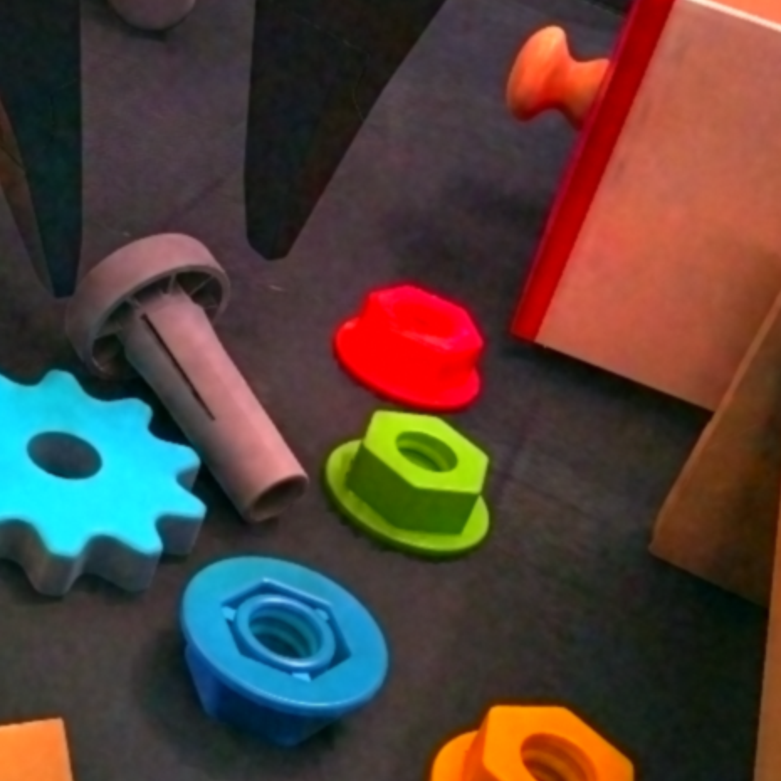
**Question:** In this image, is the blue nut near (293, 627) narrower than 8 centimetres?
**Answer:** yes

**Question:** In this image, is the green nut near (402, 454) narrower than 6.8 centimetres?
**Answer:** yes

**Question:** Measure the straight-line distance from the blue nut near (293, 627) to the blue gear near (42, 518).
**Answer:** 4.5 centimetres

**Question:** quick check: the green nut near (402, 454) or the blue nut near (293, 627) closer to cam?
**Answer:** the blue nut

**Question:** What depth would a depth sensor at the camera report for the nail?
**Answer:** 31.2 centimetres

